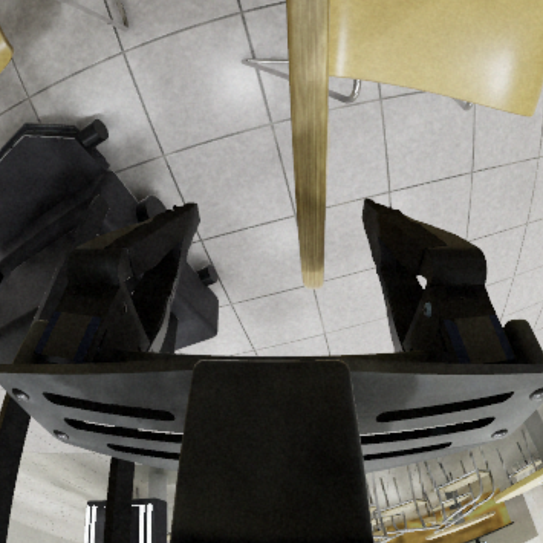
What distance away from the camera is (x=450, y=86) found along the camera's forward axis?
43.3 centimetres

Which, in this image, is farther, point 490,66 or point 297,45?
point 490,66

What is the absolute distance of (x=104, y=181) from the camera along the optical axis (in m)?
0.83

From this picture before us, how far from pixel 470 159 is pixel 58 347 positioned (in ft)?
3.96

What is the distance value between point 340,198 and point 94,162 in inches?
27.54

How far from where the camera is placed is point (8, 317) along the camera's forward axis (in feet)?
2.13

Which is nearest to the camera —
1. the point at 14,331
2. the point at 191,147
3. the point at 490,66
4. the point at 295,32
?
the point at 295,32

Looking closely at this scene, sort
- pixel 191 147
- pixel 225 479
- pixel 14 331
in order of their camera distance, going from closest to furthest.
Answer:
pixel 225 479 → pixel 14 331 → pixel 191 147

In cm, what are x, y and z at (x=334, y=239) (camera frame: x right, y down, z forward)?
(20.1, -10.3, 117.0)

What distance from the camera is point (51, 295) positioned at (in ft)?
1.72

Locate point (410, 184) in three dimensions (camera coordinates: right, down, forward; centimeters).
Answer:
(42.7, -26.5, 105.4)

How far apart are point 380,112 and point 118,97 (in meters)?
0.69

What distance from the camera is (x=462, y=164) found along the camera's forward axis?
1.02 m

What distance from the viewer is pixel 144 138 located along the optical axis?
886 millimetres

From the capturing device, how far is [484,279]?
0.09 m

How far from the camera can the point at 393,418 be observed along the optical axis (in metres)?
0.08

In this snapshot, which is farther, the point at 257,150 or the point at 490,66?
the point at 257,150

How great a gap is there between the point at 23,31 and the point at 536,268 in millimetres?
2084

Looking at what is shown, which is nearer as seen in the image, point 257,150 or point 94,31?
point 94,31

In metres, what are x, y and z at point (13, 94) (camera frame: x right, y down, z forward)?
(-0.702, -0.458, 0.738)

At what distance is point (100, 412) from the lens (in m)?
0.08

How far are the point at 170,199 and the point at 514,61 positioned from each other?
2.964ft

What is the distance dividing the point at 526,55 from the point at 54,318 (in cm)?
61.7
